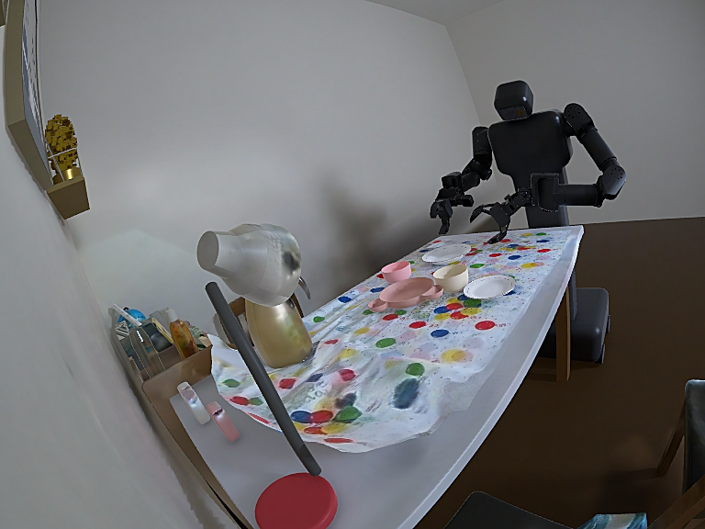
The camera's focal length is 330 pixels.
Is the camera more than 200 cm away from the gold thermos jug at (277, 349)? Reply YES or NO.
=> NO
Could you tell me how far apart the large white plate at (463, 249) and the gooseneck lamp at (307, 501) really are, in cm? Answer in a sentence.
=> I'd say 108.1 cm.
Report the depth value at the clear container at (151, 368). Answer in cm. Answer in a sentence.
=> The clear container at (151, 368) sits about 80.9 cm away.
I'm trying to figure out if the pink bear shaped plate at (387, 296) or the large white plate at (463, 249) is closer to the camera. Which? Answer in a sentence.
=> The pink bear shaped plate sits closer.
Quick check: how far is the clear container at (151, 368) from the cream bowl at (450, 279), in cm? Answer in a sentence.
=> My estimate is 91.1 cm.
